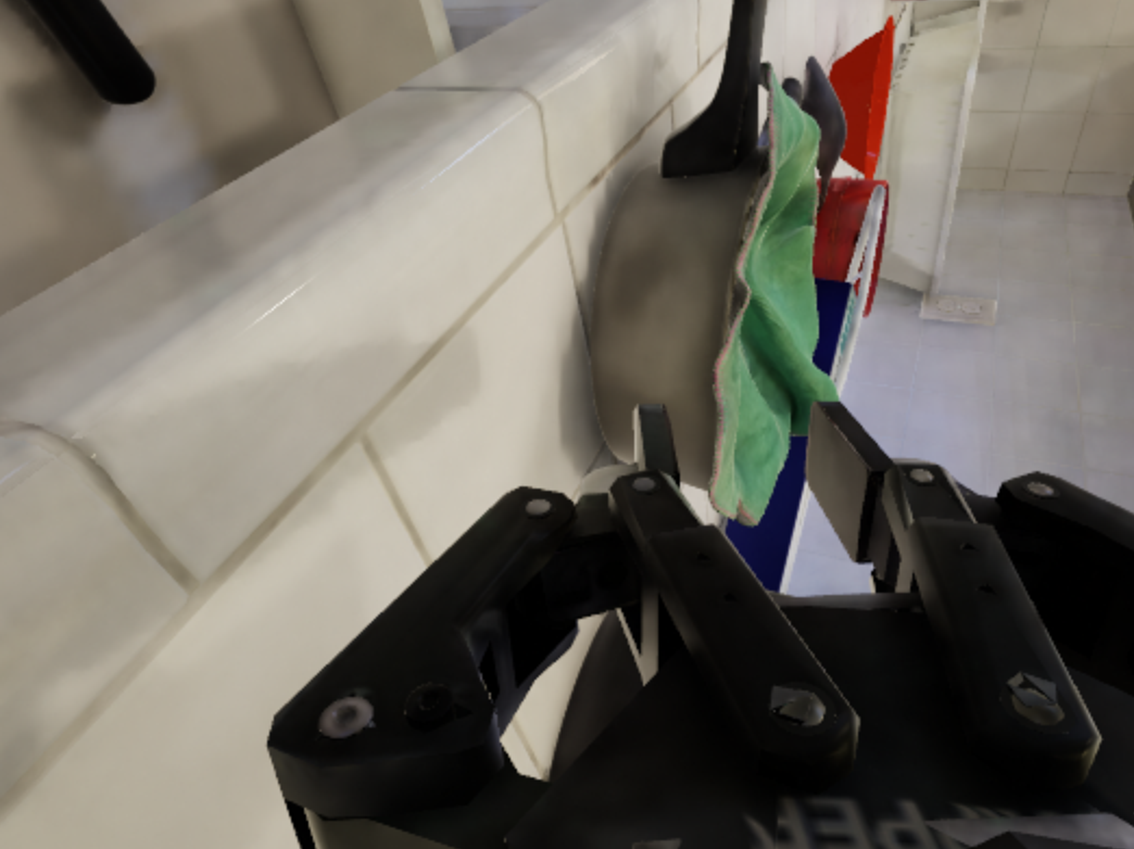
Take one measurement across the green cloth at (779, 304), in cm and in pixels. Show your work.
True size: about 17.0 cm
Opposite edges: (772, 492), (787, 95)
Size in the image = sqrt((787 - 772)^2 + (492 - 95)^2) = 397 px
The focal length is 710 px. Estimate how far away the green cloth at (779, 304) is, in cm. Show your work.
Distance from the camera = focal length * true size / size in the image = 710 * 17.0 / 397 = 30.4 cm
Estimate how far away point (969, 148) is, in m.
1.437
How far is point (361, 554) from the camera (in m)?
0.178
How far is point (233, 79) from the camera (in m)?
0.315
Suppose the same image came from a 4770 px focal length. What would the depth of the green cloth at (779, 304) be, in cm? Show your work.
Distance from the camera = focal length * true size / size in the image = 4770 * 17.0 / 397 = 204.3 cm
